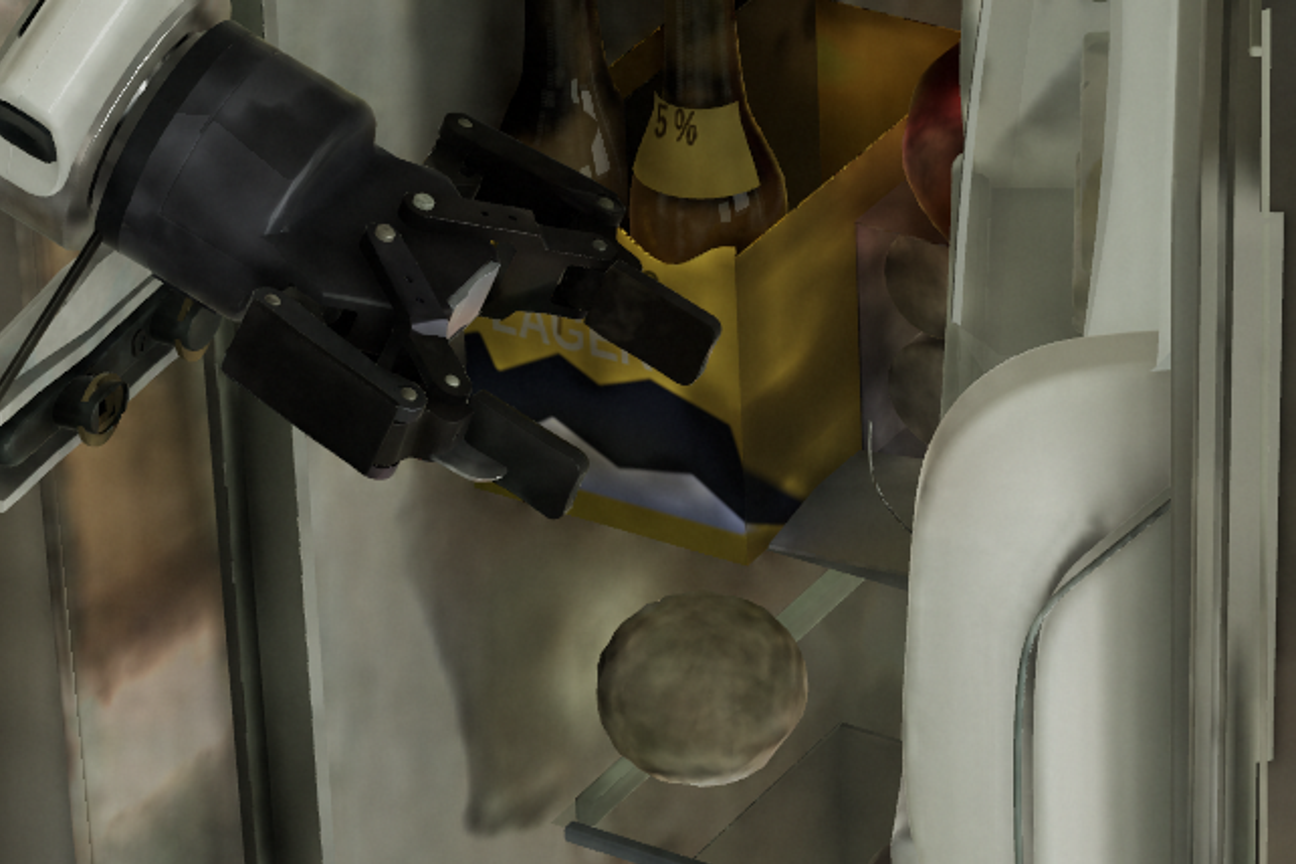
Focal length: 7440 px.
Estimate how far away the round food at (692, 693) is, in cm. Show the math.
Physical span ≈ 8.1 cm
Edge pixels: (636, 765), (762, 607)
Span in pixels = √((762 - 636)² + (765 - 607)²) = 202 px
Distance = focal length × physical span / span in pixels = 7440 × 8.1 / 202 = 298.3 cm
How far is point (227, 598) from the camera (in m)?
2.815
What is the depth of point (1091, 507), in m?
1.944
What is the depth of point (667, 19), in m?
2.720
